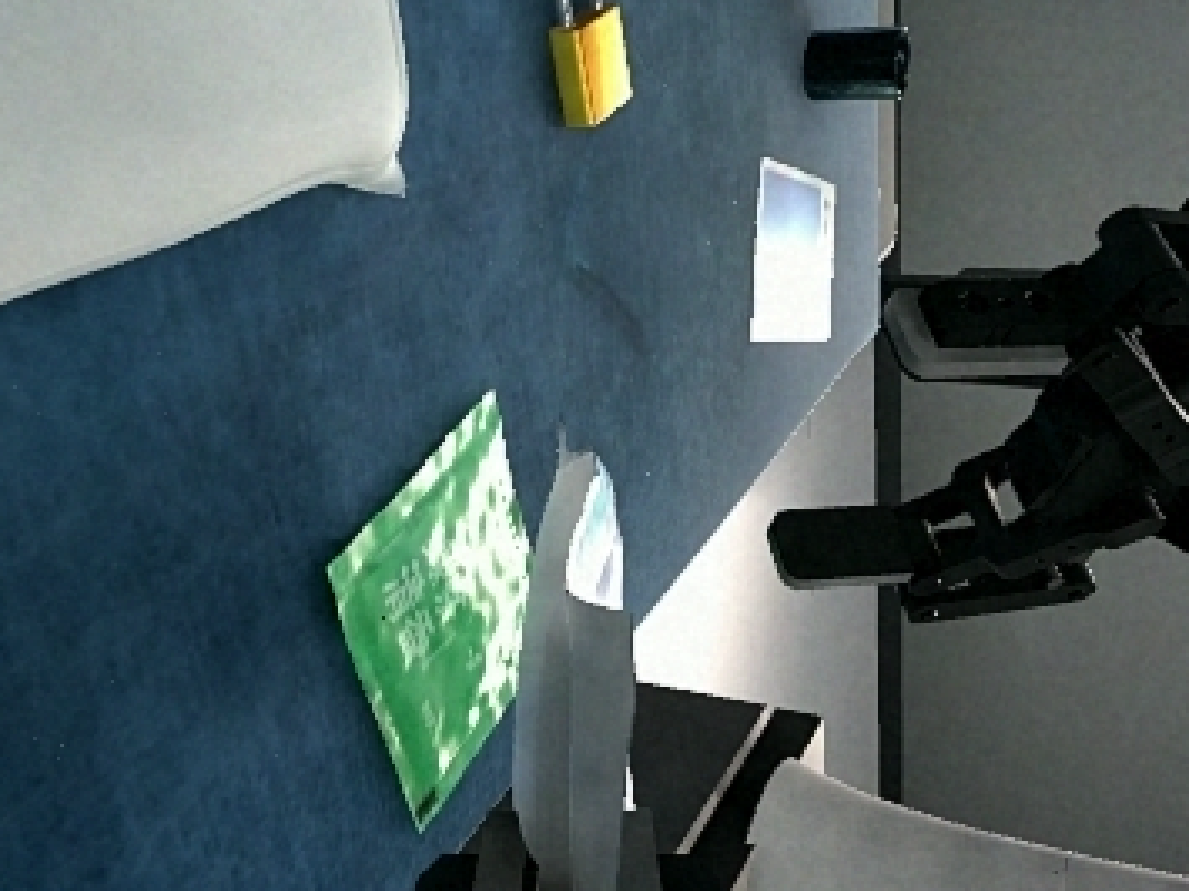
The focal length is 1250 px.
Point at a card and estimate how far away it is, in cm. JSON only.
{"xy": [805, 219], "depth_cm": 68.6}
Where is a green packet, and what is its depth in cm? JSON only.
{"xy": [406, 584], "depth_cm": 33.9}
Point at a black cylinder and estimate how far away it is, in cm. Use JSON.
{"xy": [849, 65], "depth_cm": 65.2}
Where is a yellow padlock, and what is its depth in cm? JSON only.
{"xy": [591, 85], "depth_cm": 40.7}
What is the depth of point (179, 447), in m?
0.267
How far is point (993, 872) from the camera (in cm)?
57.2
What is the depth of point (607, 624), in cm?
11.7
